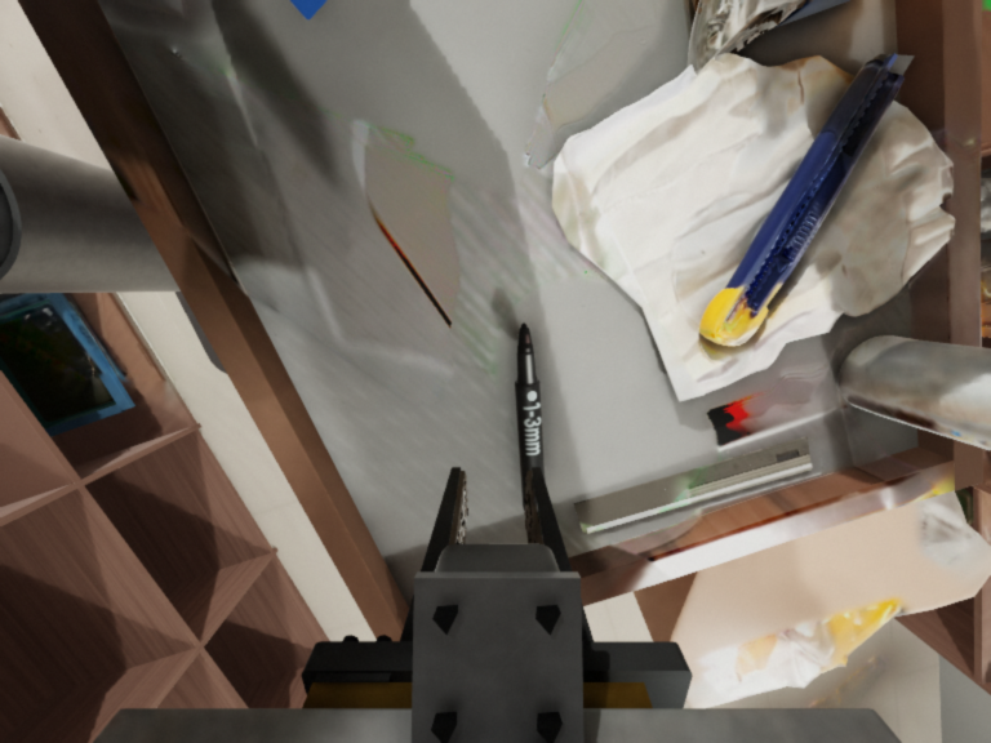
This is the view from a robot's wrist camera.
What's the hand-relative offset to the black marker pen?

2.0 centimetres right; 2.6 centimetres up; 5.8 centimetres forward

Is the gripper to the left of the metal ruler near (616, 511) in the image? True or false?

True

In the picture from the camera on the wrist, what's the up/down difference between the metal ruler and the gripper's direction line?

6.8 centimetres down

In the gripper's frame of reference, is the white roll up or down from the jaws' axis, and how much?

4.3 centimetres up

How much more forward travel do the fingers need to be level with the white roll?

4.6 centimetres

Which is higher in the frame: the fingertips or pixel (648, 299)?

Pixel (648, 299)

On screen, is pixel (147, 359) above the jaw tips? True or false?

True

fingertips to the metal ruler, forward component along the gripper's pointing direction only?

6.5 centimetres

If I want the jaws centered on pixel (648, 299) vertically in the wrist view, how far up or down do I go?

7.6 centimetres up

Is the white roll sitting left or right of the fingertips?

Right

